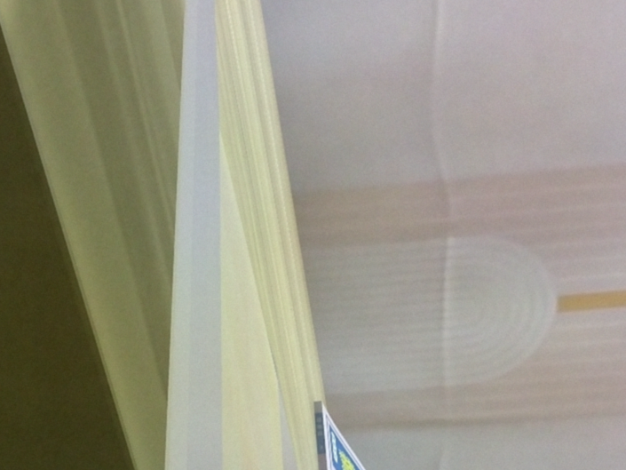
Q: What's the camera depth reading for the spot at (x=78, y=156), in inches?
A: ~5.0 inches
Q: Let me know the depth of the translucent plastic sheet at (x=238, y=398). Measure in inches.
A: ~9.7 inches
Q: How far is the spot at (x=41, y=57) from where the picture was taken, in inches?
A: ~4.6 inches
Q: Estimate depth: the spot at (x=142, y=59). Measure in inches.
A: ~7.3 inches
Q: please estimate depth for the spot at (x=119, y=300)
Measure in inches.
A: ~5.4 inches
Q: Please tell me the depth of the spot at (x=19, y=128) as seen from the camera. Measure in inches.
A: ~4.3 inches
